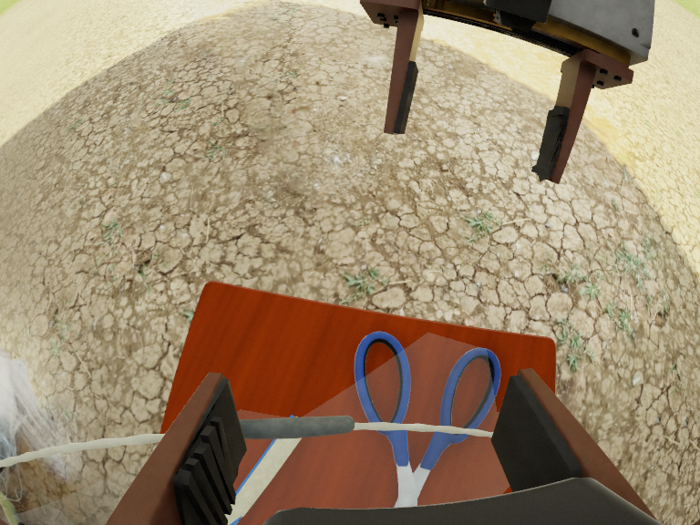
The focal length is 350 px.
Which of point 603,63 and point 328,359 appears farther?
point 328,359

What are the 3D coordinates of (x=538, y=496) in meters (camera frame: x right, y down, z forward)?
(0.012, 0.014, 0.016)

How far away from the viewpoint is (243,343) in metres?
0.218

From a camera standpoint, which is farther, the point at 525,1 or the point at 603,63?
the point at 603,63

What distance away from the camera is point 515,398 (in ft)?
0.256

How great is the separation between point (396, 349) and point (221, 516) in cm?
15.7

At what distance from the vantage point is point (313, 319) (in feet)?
0.740

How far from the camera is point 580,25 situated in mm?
105

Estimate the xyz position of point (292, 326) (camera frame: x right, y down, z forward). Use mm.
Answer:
(-38, 42, 223)

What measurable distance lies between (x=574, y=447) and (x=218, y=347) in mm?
210

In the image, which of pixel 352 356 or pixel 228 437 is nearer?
pixel 228 437

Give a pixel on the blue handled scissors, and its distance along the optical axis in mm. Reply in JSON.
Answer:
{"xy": [376, 338], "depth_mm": 211}

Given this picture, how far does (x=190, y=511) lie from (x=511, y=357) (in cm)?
21.3

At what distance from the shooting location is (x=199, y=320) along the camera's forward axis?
22.4 centimetres

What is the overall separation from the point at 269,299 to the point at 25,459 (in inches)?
6.98

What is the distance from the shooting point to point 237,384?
0.205m

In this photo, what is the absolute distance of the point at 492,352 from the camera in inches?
8.12

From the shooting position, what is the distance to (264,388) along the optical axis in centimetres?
20.5
